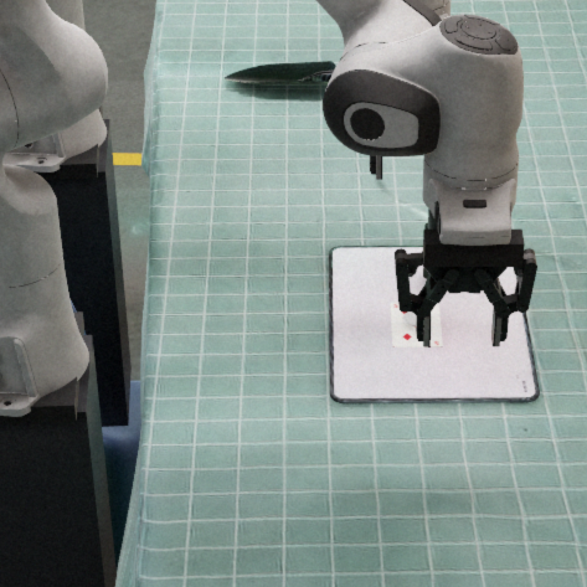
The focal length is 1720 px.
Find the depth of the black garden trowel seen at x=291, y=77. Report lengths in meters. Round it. 2.5 meters
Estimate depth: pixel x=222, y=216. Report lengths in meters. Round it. 2.2 meters
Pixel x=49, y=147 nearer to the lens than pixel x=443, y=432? nope
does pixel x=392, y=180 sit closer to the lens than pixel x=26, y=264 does nope
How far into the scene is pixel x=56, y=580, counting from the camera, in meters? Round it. 2.0 meters
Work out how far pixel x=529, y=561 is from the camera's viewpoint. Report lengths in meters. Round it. 1.7 meters
